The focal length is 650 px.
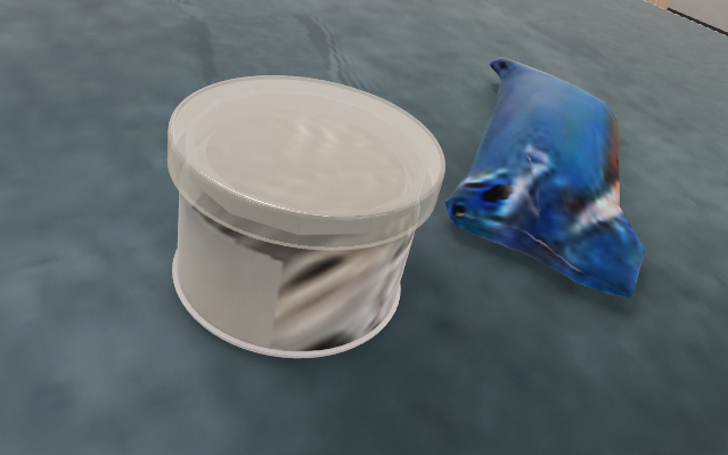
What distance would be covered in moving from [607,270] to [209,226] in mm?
107

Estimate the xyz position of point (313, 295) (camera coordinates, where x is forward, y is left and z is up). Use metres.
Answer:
(0.128, 0.010, -0.014)

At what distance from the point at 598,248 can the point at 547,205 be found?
0.018m

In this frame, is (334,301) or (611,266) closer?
(334,301)

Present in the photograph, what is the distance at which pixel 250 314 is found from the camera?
132 millimetres

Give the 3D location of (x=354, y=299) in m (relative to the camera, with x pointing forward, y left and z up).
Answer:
(0.133, 0.002, -0.015)

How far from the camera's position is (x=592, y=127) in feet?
0.742

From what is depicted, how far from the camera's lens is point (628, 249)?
183 mm

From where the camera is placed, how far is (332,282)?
12.7 centimetres

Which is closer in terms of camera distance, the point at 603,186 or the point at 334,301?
the point at 334,301

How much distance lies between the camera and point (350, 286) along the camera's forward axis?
130 millimetres

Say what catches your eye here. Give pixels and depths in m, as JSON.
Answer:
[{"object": "blue snack packet", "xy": [558, 208], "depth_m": 0.183}]

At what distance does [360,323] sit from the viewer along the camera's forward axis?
14.0 centimetres

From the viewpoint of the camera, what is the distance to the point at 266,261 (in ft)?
0.403

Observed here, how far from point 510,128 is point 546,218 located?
3.7cm

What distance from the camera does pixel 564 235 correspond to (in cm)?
17.9

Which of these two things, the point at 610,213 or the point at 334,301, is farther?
the point at 610,213

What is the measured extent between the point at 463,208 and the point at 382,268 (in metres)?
0.057
